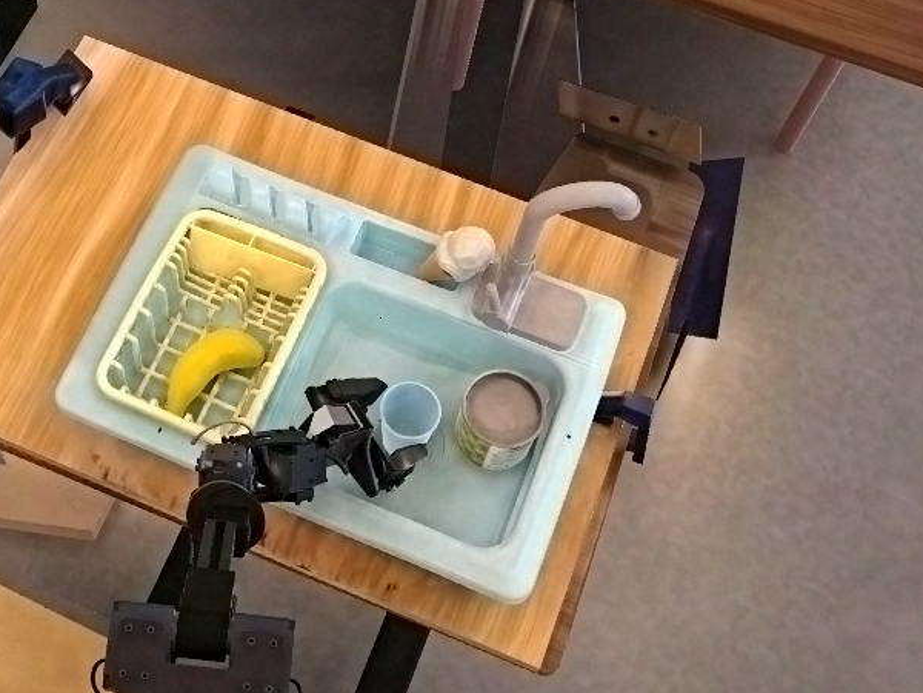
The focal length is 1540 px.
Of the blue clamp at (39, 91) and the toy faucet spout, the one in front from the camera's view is the toy faucet spout.
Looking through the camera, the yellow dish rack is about 1.3m away.
